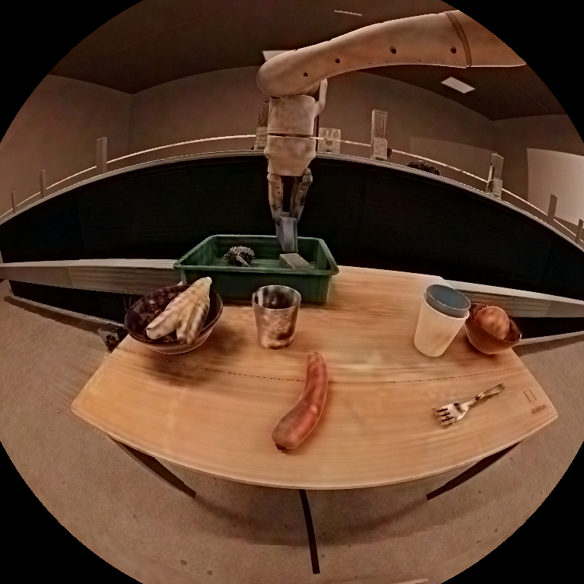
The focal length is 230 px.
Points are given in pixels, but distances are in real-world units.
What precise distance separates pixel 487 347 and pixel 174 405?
0.511m

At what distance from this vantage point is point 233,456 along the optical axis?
185 mm

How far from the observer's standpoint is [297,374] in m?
0.298

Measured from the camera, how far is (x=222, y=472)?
0.546 ft

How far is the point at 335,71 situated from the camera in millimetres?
216

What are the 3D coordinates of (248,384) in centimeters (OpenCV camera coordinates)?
(-5.8, 12.2, 27.7)

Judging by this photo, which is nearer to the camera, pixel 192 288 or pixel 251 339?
pixel 192 288

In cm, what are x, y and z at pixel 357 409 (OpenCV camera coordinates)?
(8.1, 14.5, 24.6)

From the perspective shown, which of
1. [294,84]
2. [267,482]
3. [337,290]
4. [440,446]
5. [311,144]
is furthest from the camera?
[337,290]

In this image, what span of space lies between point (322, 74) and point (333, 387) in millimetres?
451

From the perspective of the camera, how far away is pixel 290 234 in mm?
413

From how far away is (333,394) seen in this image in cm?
26.8

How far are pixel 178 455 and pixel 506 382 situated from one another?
1.665 feet

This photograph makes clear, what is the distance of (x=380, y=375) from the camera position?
0.973 ft

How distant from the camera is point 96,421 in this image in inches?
6.91

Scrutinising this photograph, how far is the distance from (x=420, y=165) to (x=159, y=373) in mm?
1168

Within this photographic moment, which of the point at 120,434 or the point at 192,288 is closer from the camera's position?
the point at 120,434

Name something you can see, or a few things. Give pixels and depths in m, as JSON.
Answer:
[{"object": "metal fork", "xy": [464, 407], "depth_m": 0.222}, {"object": "metal cup", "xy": [268, 312], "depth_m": 0.298}, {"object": "grey block", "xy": [286, 229], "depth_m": 0.406}]
